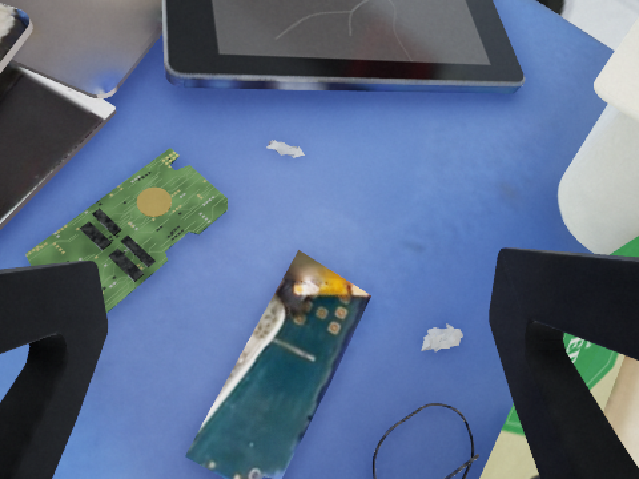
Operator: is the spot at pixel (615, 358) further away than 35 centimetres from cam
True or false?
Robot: False
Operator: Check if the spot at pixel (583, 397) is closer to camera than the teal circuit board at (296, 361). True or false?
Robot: True
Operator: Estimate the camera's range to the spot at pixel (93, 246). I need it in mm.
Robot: 213 millimetres
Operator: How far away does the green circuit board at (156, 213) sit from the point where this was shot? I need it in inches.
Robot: 8.8 inches
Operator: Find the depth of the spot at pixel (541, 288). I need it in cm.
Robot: 6.9 centimetres
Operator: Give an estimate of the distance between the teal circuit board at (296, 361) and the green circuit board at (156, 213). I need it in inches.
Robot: 3.5 inches
